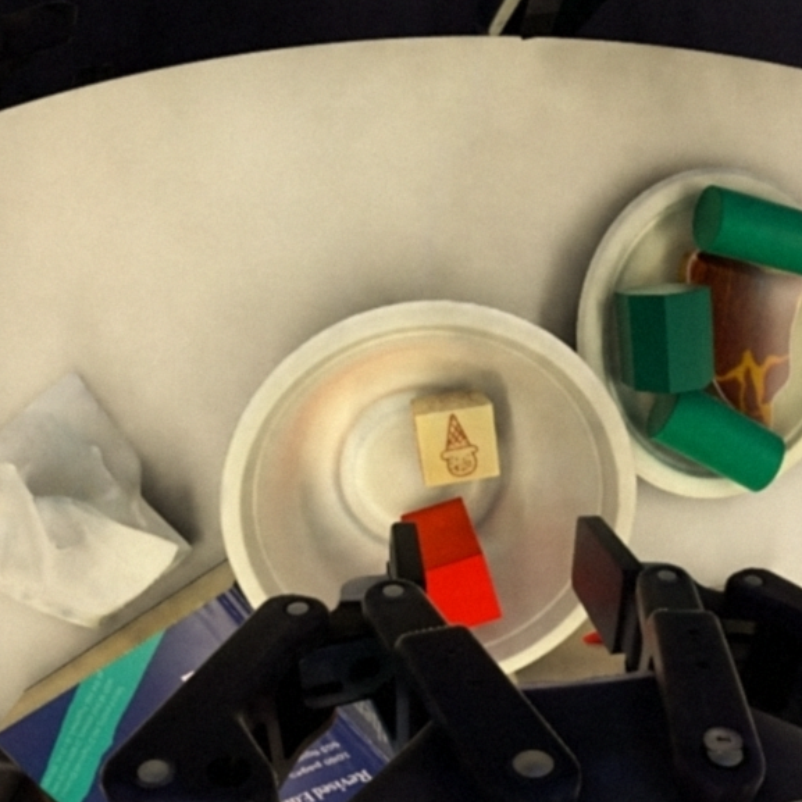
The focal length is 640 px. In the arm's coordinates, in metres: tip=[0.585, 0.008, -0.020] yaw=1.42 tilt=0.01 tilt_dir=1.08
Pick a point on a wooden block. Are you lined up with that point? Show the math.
Wooden block: at (467, 424)
Going straight down, the gripper lands at: (458, 461)
Gap right in the picture ~ 0.004 m
Gap up in the picture ~ 0.014 m
Picture right, in the arm's axes = (cos(yaw), sin(yaw)) = (cos(1.42), sin(1.42)) = (0.150, 0.989)
Picture up, in the arm's axes = (-sin(yaw), cos(yaw)) = (-0.989, 0.150)
Move = gap right * picture right + gap up * picture up = 0.004 * (0.150, 0.989) + 0.014 * (-0.989, 0.150) = (-0.013, 0.006) m
Target = tip + move = (0.585, 0.008) + (-0.013, 0.006) = (0.572, 0.014) m
Distance to move = sqrt((-0.013)**2 + 0.006**2) = 0.014 m
Lined up (within 0.02 m)? 0.014 < 0.02, so yes
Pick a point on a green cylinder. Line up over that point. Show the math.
Green cylinder: at (673, 416)
Going straight down, the gripper lands at: (458, 461)
Gap right in the picture ~ 0.092 m
Gap up in the picture ~ 0.014 m
Picture right, in the arm's axes = (cos(yaw), sin(yaw)) = (cos(1.42), sin(1.42)) = (0.150, 0.989)
Picture up, in the arm's axes = (-sin(yaw), cos(yaw)) = (-0.989, 0.150)
Move = gap right * picture right + gap up * picture up = 0.092 * (0.150, 0.989) + 0.014 * (-0.989, 0.150) = (0.000, 0.093) m
Target = tip + move = (0.585, 0.008) + (0.000, 0.093) = (0.585, 0.101) m
Distance to move = sqrt(0.000**2 + 0.093**2) = 0.093 m
Lined up to begin with (within 0.02 m)? 0.093 >= 0.02, so no
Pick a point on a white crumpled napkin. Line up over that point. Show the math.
White crumpled napkin: at (81, 541)
Going straight down, the gripper lands at: (458, 461)
Gap right in the picture ~ -0.148 m
Gap up in the picture ~ -0.023 m
Picture right, in the arm's axes = (cos(yaw), sin(yaw)) = (cos(1.42), sin(1.42)) = (0.150, 0.989)
Picture up, in the arm's axes = (-sin(yaw), cos(yaw)) = (-0.989, 0.150)
Move = gap right * picture right + gap up * picture up = -0.148 * (0.150, 0.989) + (-0.023) * (-0.989, 0.150) = (0.001, -0.150) m
Target = tip + move = (0.585, 0.008) + (0.001, -0.150) = (0.586, -0.142) m
Distance to move = sqrt(0.001**2 + (-0.150)**2) = 0.150 m
Lined up to begin with (within 0.02 m)? 0.150 >= 0.02, so no
